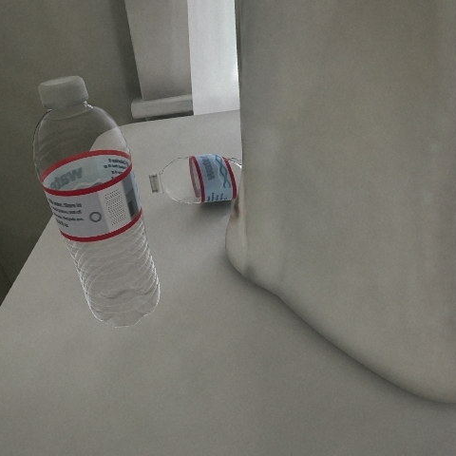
> Judging by the image, how wide do you think the water bottle at (94, 206) is (m)?
about 0.061 meters
